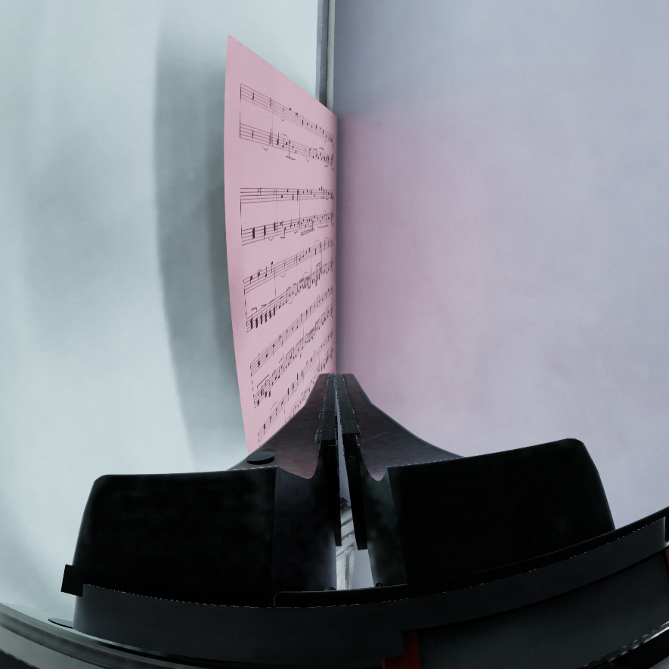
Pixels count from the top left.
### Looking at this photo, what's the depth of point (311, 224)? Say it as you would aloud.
Twenty-eight centimetres

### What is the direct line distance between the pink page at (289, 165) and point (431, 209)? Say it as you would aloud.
Eleven centimetres

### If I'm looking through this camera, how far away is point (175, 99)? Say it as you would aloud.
Twenty centimetres

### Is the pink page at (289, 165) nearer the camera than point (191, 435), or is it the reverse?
The pink page at (289, 165)

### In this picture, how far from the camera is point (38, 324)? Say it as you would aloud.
Eighteen centimetres

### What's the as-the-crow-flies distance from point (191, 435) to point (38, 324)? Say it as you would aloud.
Fourteen centimetres

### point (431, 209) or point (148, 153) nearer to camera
Point (148, 153)

